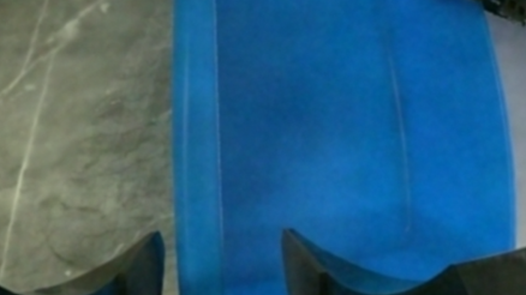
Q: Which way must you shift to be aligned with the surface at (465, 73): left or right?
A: right
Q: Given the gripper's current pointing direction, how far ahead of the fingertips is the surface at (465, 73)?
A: ~0.16 meters
